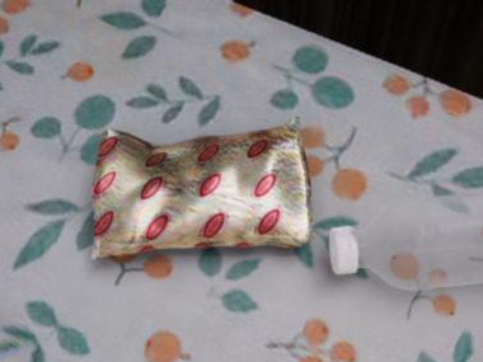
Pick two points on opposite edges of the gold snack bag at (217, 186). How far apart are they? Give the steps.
Actual size ~ 15.0 cm
Opposite edges: (93, 194), (310, 181)
Apparent size = sqrt((310 - 93)**2 + (194 - 181)**2) = 217 px
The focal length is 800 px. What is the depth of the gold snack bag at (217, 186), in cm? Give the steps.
Depth = focal length * actual size / apparent size = 800 * 15.0 / 217 = 55.3 cm
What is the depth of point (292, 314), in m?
0.538
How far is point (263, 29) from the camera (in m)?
0.680
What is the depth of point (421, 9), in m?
0.873
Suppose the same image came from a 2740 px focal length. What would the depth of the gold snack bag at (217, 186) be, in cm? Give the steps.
Depth = focal length * actual size / apparent size = 2740 * 15.0 / 217 = 189.4 cm
